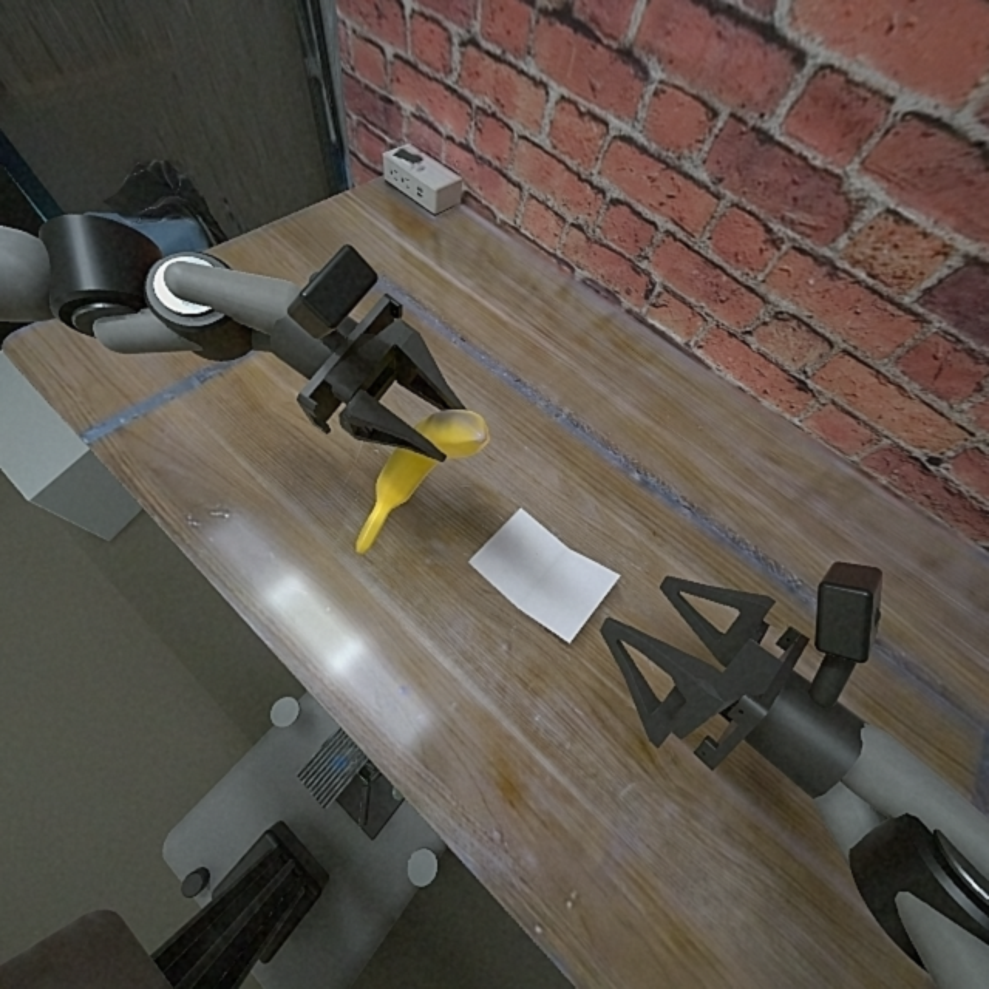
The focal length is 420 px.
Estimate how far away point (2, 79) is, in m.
1.106
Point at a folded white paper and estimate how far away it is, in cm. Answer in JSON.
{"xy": [552, 566], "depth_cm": 52.1}
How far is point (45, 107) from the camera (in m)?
1.192
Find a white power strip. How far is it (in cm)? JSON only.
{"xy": [442, 183], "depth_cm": 76.8}
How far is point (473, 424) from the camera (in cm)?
27.7
